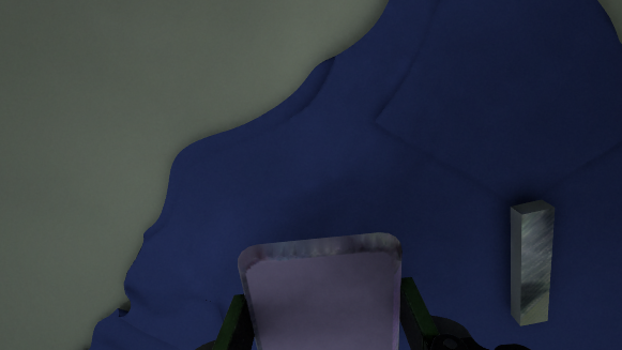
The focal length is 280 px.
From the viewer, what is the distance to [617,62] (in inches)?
6.60

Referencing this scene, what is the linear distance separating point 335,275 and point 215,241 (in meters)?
0.123

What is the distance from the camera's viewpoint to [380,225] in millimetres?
215

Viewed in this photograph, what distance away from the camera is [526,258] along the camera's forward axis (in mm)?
203

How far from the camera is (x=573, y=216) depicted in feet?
0.690

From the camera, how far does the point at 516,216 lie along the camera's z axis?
19.6cm

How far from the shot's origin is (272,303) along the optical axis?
0.444ft

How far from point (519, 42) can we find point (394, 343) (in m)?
0.189

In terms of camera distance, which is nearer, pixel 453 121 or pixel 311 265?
pixel 311 265

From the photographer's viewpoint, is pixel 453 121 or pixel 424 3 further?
pixel 453 121

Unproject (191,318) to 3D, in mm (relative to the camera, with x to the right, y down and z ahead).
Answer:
(-101, 122, 241)

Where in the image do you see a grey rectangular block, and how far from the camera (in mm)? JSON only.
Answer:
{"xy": [529, 239], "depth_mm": 197}

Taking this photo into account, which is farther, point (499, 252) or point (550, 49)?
point (499, 252)

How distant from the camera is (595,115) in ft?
0.589

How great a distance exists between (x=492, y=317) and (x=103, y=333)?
35.0 centimetres

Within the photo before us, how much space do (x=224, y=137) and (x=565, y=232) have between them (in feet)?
0.889

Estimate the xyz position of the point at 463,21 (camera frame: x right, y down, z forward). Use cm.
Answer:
(9.0, -9.0, 16.3)

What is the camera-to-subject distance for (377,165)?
19.5 cm
